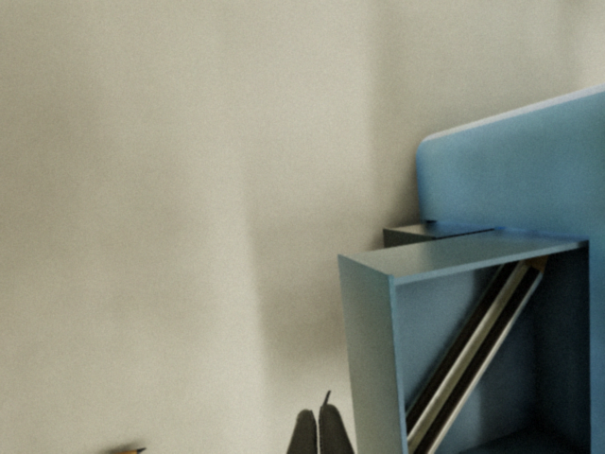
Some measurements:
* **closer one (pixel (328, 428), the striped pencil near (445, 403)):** pixel (328, 428)
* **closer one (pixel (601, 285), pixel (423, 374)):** pixel (601, 285)
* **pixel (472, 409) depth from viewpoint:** 14.6 cm
